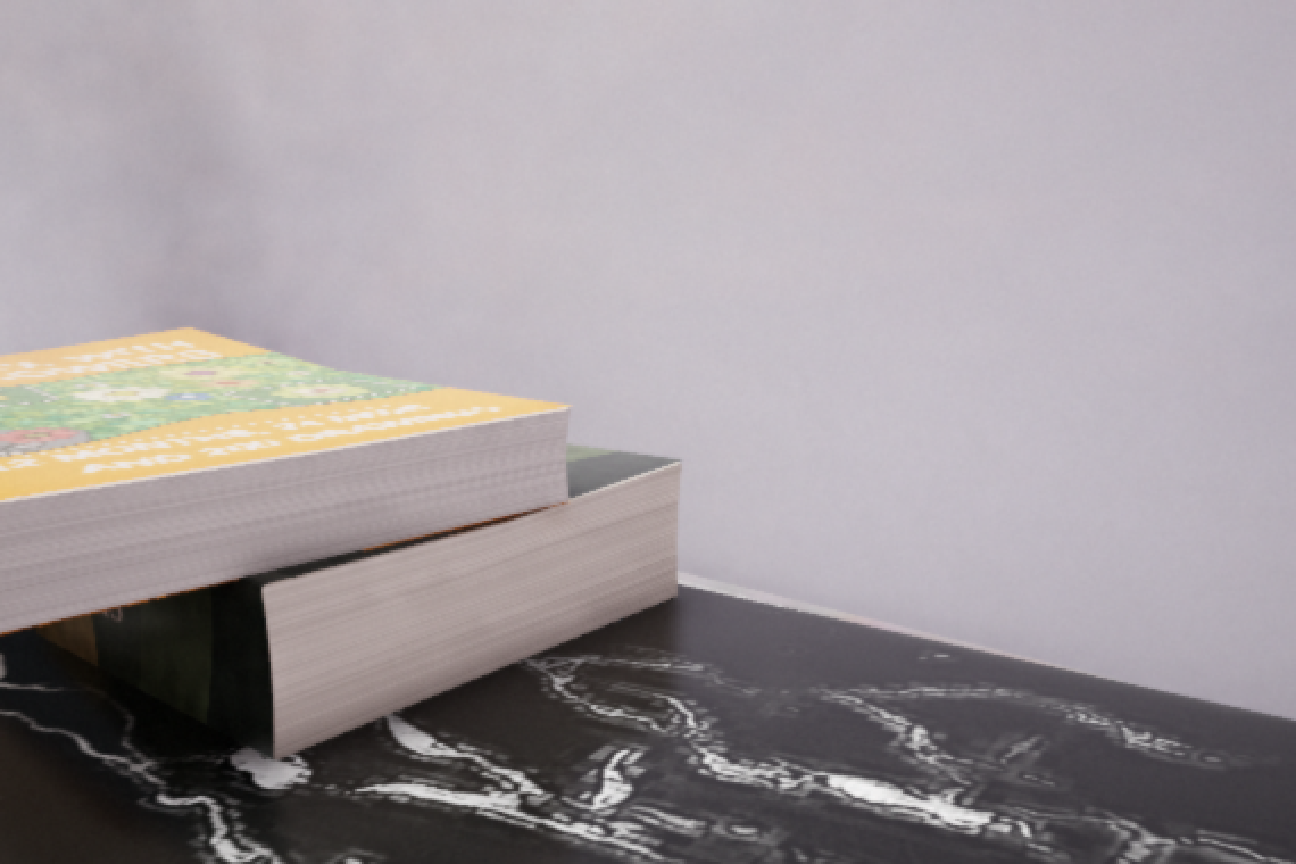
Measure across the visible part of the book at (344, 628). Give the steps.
Physical span ≈ 13.6 cm
Opposite edges: (150, 695), (677, 514)
Span in the image = √((677 − 150)² + (695 − 514)²) = 557 px
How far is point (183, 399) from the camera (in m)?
0.271
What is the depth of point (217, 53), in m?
0.498
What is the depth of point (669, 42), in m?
0.365
